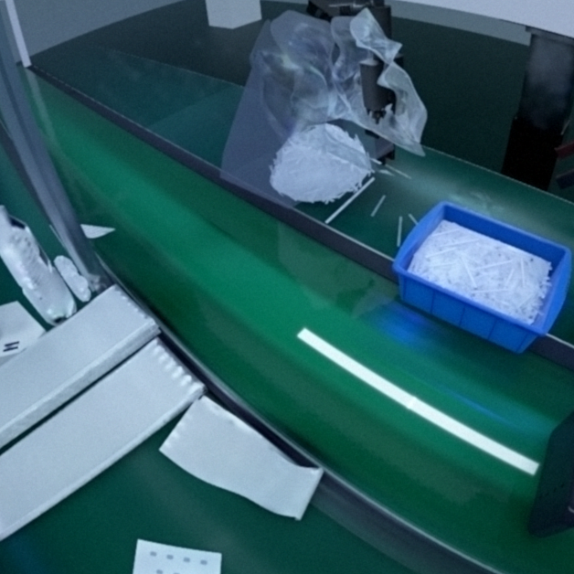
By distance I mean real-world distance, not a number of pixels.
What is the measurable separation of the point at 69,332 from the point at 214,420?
278mm

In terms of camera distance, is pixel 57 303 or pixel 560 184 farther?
pixel 57 303

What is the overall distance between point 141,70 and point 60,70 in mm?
597

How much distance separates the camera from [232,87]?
1237mm

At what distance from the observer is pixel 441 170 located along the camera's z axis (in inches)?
32.91

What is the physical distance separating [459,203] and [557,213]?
0.695ft

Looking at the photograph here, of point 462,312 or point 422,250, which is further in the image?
point 422,250

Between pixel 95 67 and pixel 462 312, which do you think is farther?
pixel 95 67

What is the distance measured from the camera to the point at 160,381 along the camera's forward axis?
568 mm

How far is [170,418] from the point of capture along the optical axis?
0.54 meters

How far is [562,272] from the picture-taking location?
52.0 cm

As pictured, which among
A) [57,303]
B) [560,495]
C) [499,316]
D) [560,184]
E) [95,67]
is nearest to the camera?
[560,495]

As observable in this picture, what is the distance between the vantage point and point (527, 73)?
840 millimetres

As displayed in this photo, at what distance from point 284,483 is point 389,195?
1.896 feet

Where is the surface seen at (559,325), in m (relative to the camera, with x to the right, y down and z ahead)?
(0.416, 0.083, 0.552)

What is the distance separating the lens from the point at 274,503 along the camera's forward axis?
0.45 m

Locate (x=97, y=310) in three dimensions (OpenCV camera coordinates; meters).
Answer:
(-0.307, 0.050, 0.635)

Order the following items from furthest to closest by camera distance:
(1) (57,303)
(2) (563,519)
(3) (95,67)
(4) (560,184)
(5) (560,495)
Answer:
1. (3) (95,67)
2. (1) (57,303)
3. (4) (560,184)
4. (5) (560,495)
5. (2) (563,519)

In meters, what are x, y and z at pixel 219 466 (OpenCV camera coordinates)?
(-0.087, 0.233, 0.501)

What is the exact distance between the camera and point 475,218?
2.049 feet

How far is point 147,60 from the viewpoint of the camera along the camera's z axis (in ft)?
5.09

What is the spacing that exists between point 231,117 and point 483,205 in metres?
0.72

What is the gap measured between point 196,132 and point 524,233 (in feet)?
2.79
